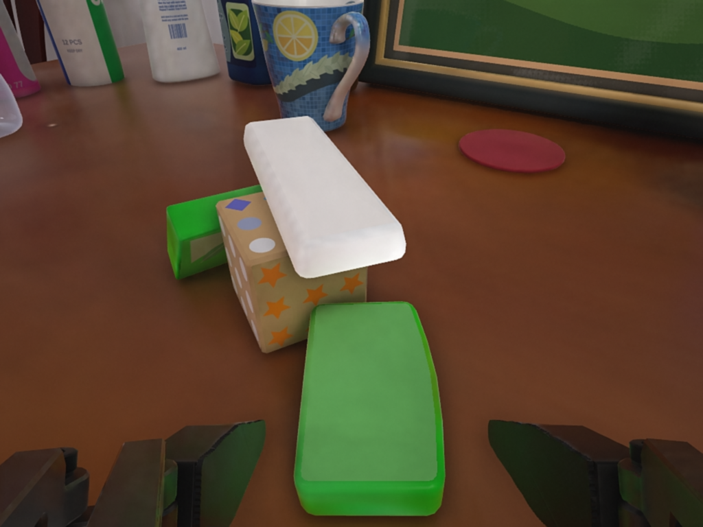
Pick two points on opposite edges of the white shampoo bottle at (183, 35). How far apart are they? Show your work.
Physical span ≈ 7.7 cm
Edge pixels: (146, 43), (210, 31)
Apparent span = √((210 - 146)² + (43 - 31)²) = 65 px
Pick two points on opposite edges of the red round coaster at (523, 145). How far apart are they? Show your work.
Physical span ≈ 8.7 cm
Edge pixels: (458, 144), (564, 157)
Apparent span = √((564 - 458)² + (157 - 144)²) = 107 px
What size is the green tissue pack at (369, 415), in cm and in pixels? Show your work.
Physical span ≈ 8.1 cm
Edge pixels: (369, 302), (369, 515)
Apparent span = 515 - 302 = 213 px
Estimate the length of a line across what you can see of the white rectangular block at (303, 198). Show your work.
Physical span ≈ 4.1 cm
Edge pixels: (271, 212), (360, 175)
Apparent span = √((360 - 271)² + (212 - 175)²) = 96 px
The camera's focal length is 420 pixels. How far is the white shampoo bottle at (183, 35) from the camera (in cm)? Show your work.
Distance from the camera = focal length · physical span / apparent span = 420 · 7.7 / 65 = 49.8 cm
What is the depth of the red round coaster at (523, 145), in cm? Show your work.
Distance from the camera = focal length · physical span / apparent span = 420 · 8.7 / 107 = 34.1 cm
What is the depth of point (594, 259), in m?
0.250
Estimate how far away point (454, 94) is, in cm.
47.3
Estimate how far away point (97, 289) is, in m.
0.226
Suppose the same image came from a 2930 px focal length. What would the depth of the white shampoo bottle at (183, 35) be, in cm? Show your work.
Distance from the camera = focal length · physical span / apparent span = 2930 · 7.7 / 65 = 347.1 cm
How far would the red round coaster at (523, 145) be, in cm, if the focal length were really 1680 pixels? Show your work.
Distance from the camera = focal length · physical span / apparent span = 1680 · 8.7 / 107 = 136.6 cm
